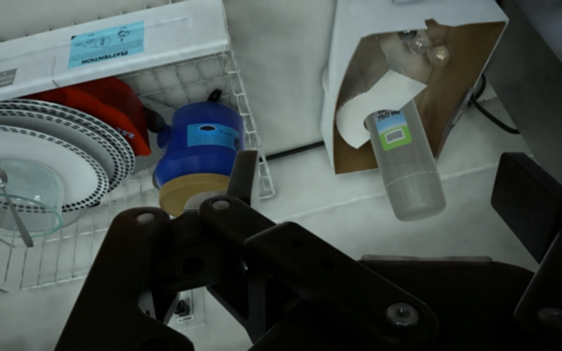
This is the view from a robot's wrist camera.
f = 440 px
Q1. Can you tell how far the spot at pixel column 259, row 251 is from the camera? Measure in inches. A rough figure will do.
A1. Its depth is about 4 inches.

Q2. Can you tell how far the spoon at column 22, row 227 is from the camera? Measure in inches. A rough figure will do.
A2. Its depth is about 29 inches.

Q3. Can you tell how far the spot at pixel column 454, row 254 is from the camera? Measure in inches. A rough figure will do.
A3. Its depth is about 31 inches.

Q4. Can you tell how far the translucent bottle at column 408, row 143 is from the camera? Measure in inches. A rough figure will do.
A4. Its depth is about 28 inches.

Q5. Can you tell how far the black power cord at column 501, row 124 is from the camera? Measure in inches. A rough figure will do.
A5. Its depth is about 29 inches.

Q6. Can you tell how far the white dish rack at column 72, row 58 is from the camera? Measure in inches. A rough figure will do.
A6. Its depth is about 22 inches.

